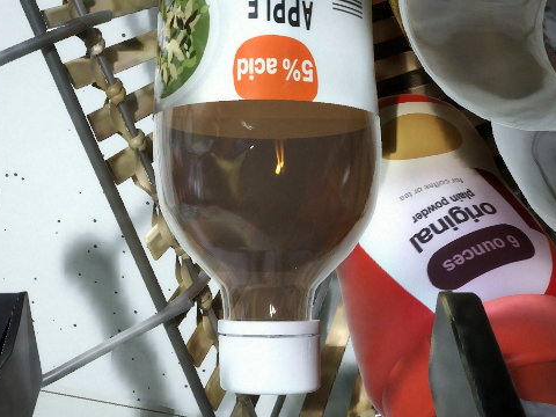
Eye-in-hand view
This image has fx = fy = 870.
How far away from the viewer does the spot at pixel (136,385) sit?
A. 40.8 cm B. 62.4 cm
A

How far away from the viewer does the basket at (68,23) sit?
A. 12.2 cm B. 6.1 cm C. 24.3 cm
C

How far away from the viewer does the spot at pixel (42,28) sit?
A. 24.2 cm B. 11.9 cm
A

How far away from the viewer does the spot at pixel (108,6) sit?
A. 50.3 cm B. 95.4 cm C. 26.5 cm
C

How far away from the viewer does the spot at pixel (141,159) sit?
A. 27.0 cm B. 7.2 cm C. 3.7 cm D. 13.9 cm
A

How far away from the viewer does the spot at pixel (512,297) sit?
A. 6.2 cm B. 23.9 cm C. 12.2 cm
B

